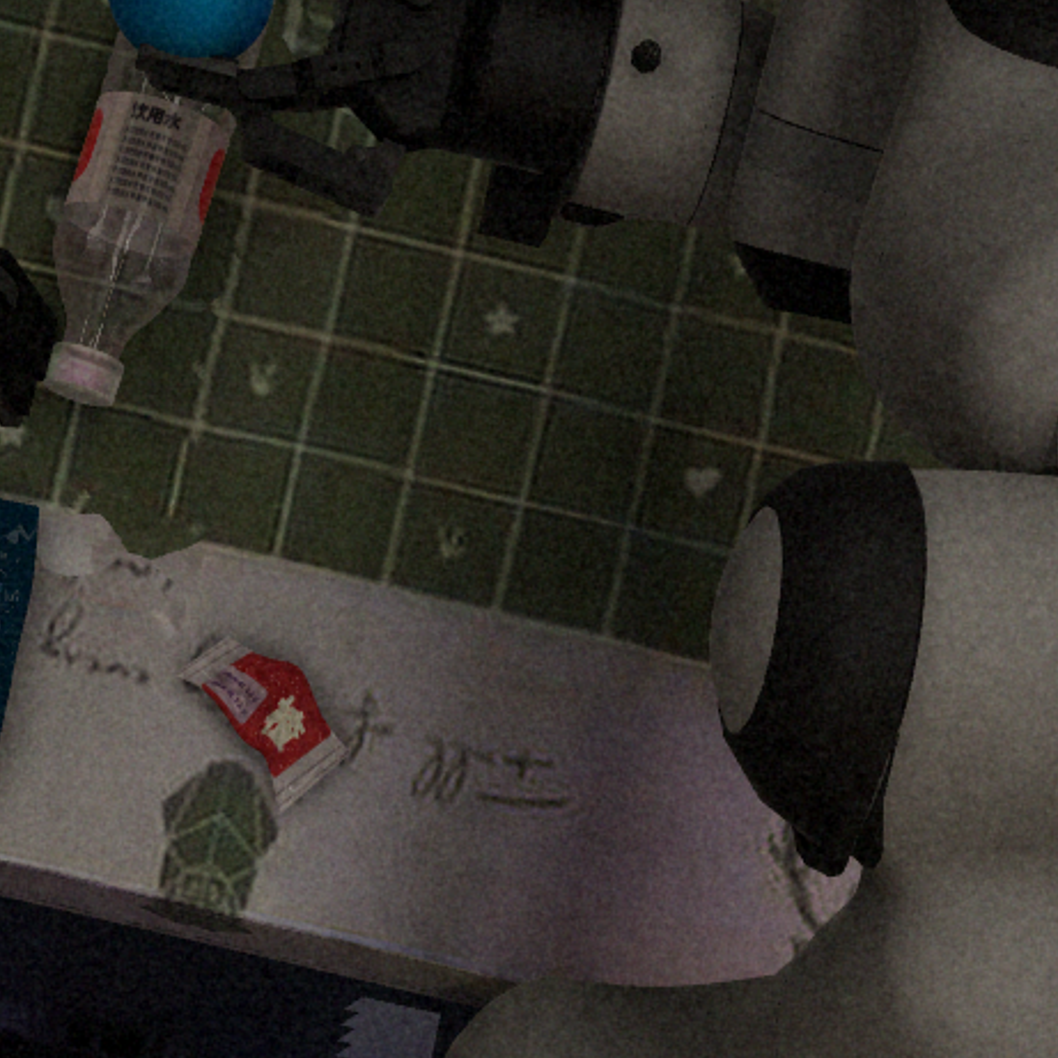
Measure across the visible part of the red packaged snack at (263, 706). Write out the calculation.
Actual span ≈ 7.1 cm
Edges: (218, 644), (318, 780)
Apparent span = √((318 - 218)² + (780 - 644)²) = 169 px
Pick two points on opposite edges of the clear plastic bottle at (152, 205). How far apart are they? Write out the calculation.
Actual span ≈ 5.7 cm
Edges: (73, 180), (203, 222)
Apparent span = √((203 - 73)² + (222 - 180)²) = 137 px
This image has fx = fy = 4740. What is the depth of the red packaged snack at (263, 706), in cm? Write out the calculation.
Distance from the camera = focal length · actual span / apparent span = 4740 · 7.1 / 169 = 199.1 cm
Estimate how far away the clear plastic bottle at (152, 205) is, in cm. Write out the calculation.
Distance from the camera = focal length · actual span / apparent span = 4740 · 5.7 / 137 = 197.2 cm
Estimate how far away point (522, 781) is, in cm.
202.3
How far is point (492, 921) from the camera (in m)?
2.015
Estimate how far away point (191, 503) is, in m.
2.018
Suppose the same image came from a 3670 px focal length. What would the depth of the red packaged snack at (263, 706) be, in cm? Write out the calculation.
Distance from the camera = focal length · actual span / apparent span = 3670 · 7.1 / 169 = 154.2 cm
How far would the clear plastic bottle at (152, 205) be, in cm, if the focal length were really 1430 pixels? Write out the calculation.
Distance from the camera = focal length · actual span / apparent span = 1430 · 5.7 / 137 = 59.5 cm
